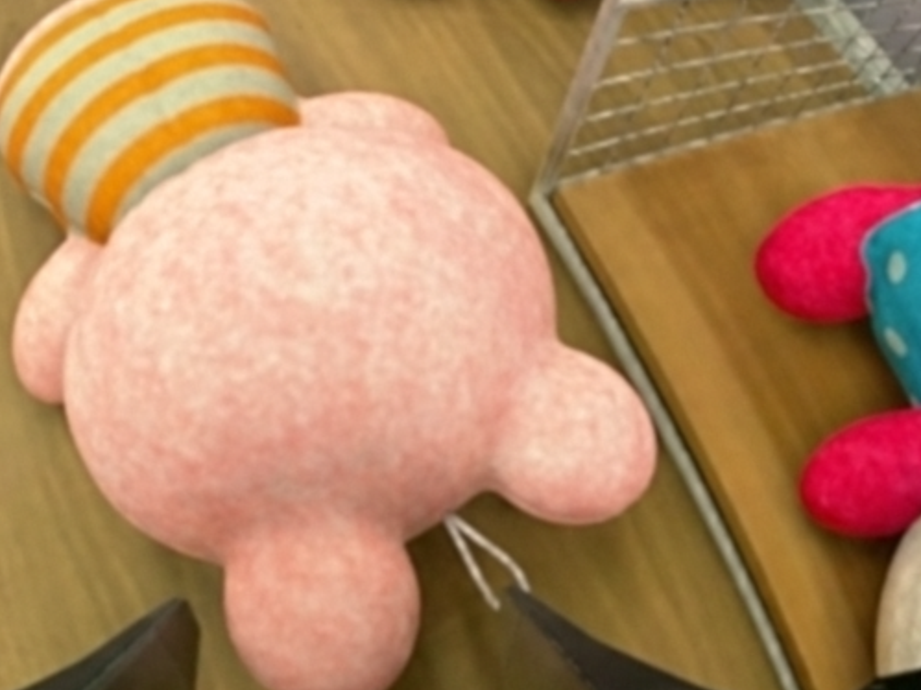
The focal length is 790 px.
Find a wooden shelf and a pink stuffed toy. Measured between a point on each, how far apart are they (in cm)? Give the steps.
Wooden shelf: pixel (750, 395), depth ≈ 19.4 cm
Pink stuffed toy: pixel (198, 331), depth ≈ 13.0 cm
Gap in the image plane ≈ 13.1 cm
Depth gap = 19.4 − 13.0 = 6.4 cm
Total distance = √(gap in the image plane² + depth gap²) = √(13.1² + 6.4²) = 14.6 cm
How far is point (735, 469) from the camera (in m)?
0.188
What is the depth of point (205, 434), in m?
0.130
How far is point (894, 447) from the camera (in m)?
0.157
